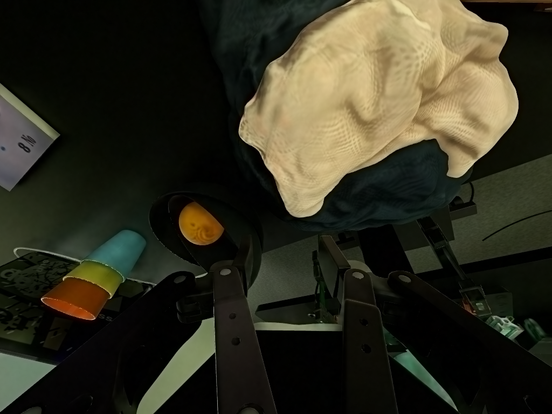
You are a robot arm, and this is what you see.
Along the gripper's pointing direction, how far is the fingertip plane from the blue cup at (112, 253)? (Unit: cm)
18.3 centimeters
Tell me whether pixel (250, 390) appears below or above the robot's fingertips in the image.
below
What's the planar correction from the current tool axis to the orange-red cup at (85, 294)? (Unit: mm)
left by 301 millimeters / down by 150 millimeters
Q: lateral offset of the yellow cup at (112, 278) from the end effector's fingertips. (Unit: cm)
left by 29.0 centimeters
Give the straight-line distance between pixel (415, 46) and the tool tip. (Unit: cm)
14.5 centimeters
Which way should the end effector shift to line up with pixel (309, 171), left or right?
right
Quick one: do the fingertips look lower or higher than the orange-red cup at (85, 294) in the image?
higher
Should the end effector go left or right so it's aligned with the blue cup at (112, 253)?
left
